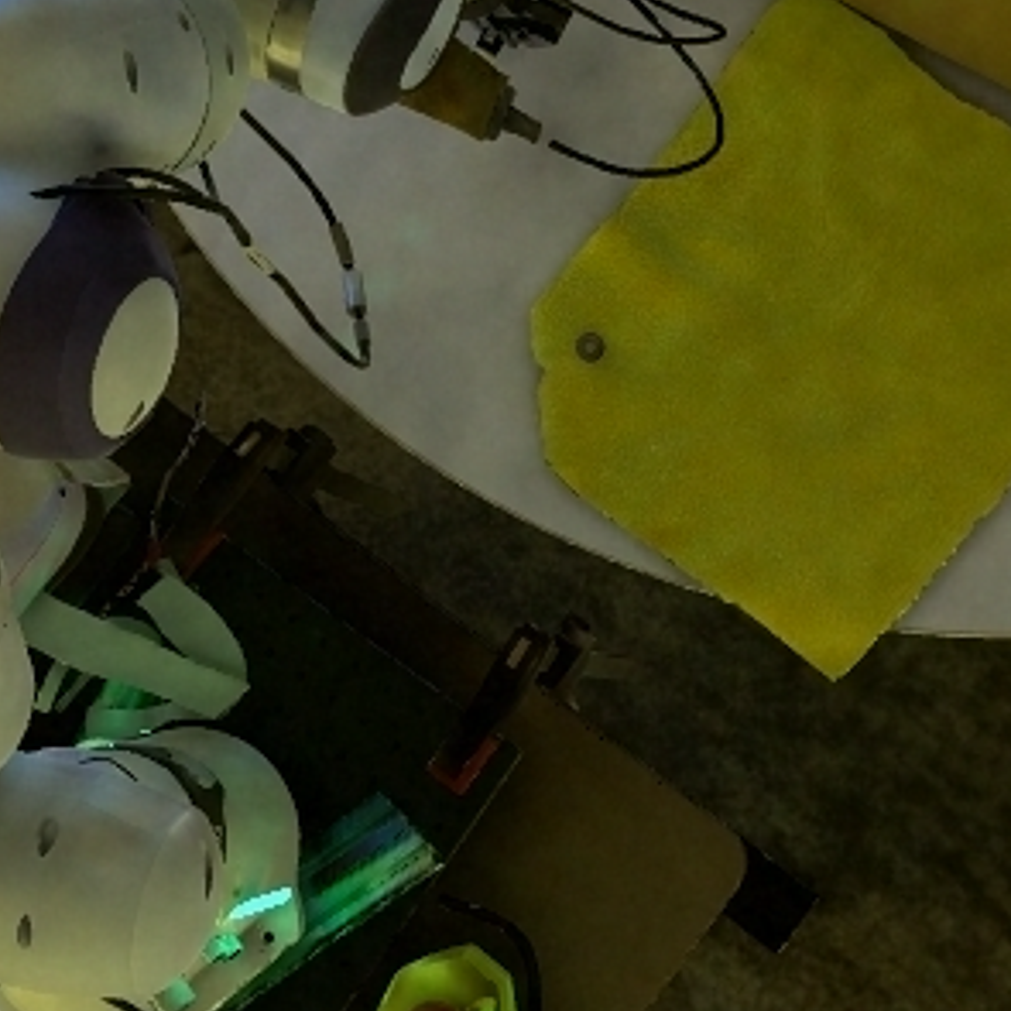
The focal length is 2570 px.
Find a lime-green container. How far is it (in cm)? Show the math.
Location: (430, 1009)
Opposite edges: (381, 1007), (517, 1007)
Size in the image = 517 - 381 = 136 px
True size ~ 8.1 cm
Distance = focal length * true size / size in the image = 2570 * 8.1 / 136 = 153.1 cm
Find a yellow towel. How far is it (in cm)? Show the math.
Location: (885, 399)
Opposite edges: (654, 551), (988, 113)
Size in the image = sqrt((988 - 654)**2 + (551 - 113)**2) = 551 px
True size ~ 36.0 cm
Distance = focal length * true size / size in the image = 2570 * 36.0 / 551 = 167.9 cm
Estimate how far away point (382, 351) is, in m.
1.706
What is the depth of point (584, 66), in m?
1.729
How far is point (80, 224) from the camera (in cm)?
104.6
